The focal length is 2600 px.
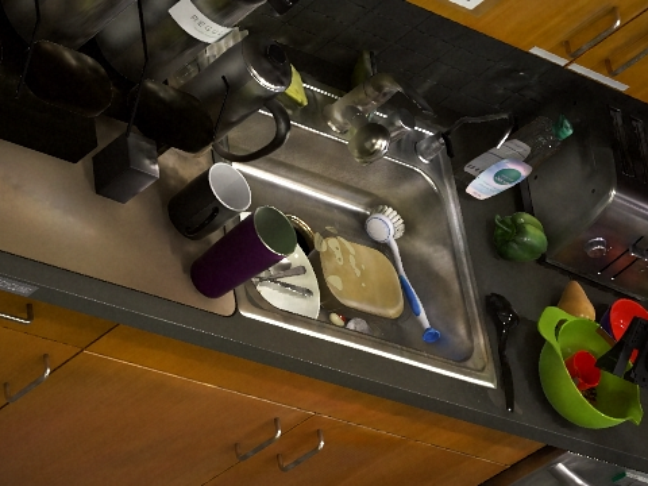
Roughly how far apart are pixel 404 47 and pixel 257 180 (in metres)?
0.336

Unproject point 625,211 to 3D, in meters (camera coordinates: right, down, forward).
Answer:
(0.506, -0.053, 4.370)

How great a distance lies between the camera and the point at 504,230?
171.29 inches

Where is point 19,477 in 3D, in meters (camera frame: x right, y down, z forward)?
(-0.486, 0.374, 4.144)

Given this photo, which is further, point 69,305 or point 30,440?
point 30,440

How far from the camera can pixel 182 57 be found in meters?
3.788

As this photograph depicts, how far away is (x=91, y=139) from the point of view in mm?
3705

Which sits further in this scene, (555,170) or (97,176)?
(555,170)

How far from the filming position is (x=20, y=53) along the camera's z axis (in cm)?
369.2

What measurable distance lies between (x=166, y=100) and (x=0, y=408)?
557mm

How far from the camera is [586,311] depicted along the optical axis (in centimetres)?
436.8

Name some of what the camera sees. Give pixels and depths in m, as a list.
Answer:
- purple mug (254, 257): 3.714 m
- black mug (201, 215): 3.793 m

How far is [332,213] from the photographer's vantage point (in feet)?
14.238

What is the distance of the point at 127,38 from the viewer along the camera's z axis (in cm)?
376.9

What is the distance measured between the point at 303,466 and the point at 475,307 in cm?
38.6

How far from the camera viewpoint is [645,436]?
4.431m

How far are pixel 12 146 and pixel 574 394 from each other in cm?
106.2

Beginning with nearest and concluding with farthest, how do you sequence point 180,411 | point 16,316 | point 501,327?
point 16,316, point 180,411, point 501,327
